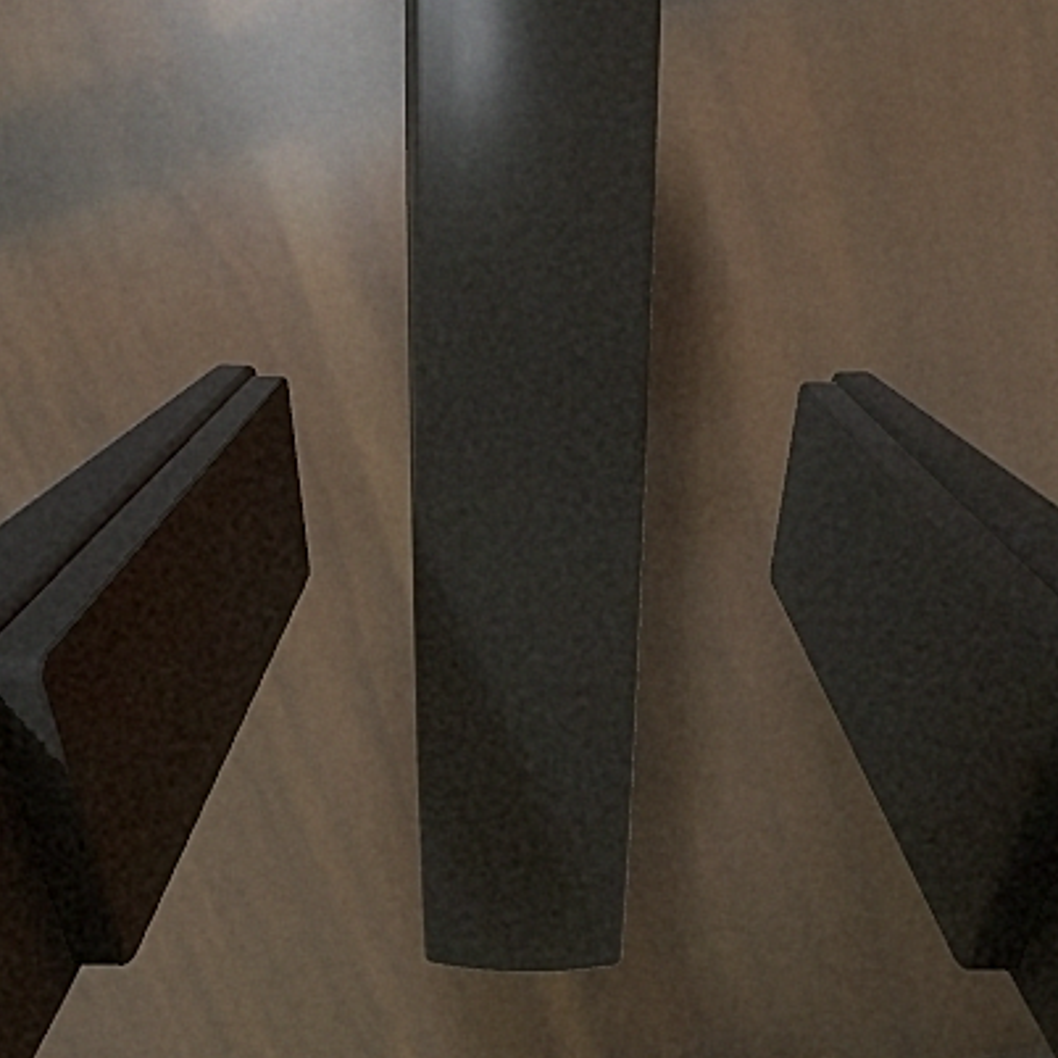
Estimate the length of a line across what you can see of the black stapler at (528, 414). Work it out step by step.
True size: about 2.6 cm
Opposite edges: (411, 414), (647, 414)
Apparent size = 647 - 411 = 236 px
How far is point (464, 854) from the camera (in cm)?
10.7
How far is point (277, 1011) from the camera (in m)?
0.163
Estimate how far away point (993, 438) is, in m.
0.142
